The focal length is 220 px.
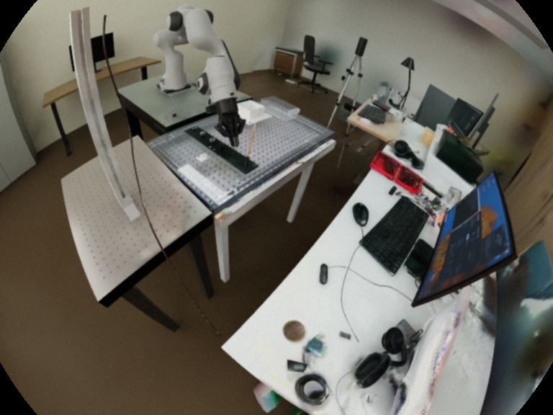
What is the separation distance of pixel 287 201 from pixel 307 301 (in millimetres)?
1259

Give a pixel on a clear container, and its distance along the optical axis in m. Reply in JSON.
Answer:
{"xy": [278, 110], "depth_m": 1.054}

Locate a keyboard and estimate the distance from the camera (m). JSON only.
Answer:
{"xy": [386, 238], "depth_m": 0.721}

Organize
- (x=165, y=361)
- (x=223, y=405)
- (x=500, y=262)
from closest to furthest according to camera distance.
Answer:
(x=500, y=262)
(x=223, y=405)
(x=165, y=361)

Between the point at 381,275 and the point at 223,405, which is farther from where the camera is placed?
the point at 223,405

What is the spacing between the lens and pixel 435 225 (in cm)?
84.2

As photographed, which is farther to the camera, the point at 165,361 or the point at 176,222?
the point at 165,361

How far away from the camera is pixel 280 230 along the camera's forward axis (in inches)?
61.65

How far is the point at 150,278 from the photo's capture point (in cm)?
114.3

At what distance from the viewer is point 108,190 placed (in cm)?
59.4

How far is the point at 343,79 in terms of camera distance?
4.975 feet

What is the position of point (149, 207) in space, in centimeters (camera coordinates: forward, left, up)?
(58.5, 38.5, -0.1)

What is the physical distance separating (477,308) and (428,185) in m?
0.774

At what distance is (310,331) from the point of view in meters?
0.491

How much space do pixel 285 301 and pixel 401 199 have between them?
722mm

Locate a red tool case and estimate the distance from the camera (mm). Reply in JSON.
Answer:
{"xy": [407, 181], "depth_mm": 1006}

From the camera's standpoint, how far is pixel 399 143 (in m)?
1.156

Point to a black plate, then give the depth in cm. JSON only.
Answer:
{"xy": [237, 161], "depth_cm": 78.2}

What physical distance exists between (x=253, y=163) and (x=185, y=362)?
105.5cm

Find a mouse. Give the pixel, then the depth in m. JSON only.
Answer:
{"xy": [358, 208], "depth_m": 0.774}

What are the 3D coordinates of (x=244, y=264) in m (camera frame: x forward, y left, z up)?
(1.339, 0.203, -0.362)

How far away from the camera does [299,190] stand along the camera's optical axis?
4.553 feet
